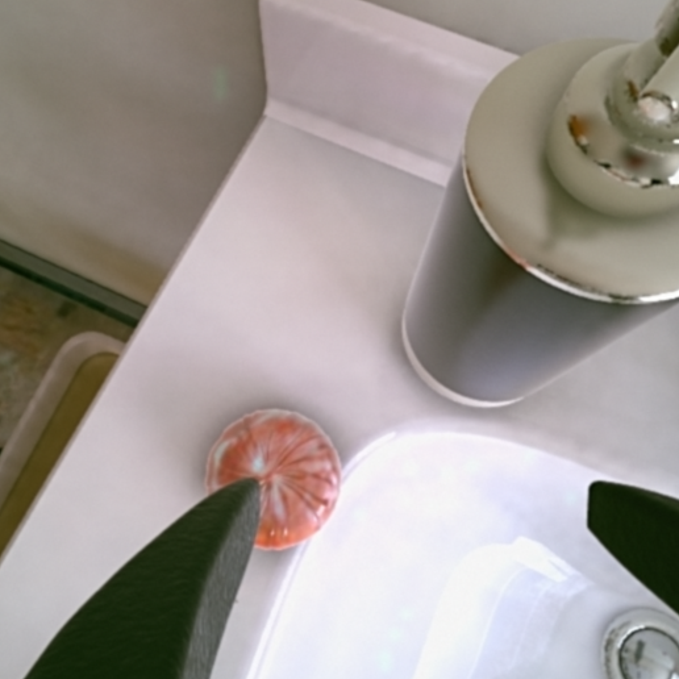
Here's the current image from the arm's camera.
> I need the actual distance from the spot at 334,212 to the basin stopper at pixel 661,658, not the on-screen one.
29.9 cm
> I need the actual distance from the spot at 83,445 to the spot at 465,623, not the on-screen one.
21.8 cm
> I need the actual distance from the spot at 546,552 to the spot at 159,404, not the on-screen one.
23.3 cm
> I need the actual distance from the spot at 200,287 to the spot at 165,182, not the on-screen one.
26.0 cm
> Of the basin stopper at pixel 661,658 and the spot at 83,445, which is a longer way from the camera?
the basin stopper at pixel 661,658
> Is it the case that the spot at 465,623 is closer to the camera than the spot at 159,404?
no
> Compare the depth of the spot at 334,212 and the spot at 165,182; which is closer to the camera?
the spot at 334,212
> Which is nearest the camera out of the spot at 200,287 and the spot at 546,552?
the spot at 200,287
